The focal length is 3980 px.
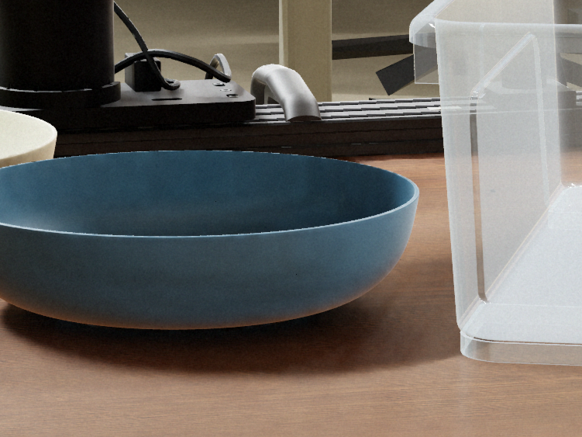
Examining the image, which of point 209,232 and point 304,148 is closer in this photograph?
point 209,232

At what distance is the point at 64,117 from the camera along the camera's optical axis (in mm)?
2003

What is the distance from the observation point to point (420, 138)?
2058 mm

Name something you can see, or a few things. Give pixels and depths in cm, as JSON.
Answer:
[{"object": "blue bowl", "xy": [125, 266], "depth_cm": 159.0}]

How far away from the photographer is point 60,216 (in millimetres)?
1759

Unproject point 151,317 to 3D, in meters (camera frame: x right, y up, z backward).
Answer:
(-0.056, -0.040, -1.605)

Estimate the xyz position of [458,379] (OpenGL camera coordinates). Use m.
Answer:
(0.065, -0.063, -1.557)

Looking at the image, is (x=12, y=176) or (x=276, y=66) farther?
(x=276, y=66)

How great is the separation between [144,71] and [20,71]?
2.92 inches

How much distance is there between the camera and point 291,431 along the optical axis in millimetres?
1476

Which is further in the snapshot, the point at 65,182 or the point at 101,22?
the point at 101,22

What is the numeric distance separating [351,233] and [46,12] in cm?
42.3

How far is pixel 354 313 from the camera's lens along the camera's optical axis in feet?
5.50

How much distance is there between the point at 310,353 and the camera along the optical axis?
5.259ft

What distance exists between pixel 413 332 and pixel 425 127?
42.3 centimetres

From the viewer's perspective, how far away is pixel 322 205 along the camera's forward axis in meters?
1.76

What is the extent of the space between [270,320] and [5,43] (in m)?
0.43

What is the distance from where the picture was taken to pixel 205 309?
5.253ft
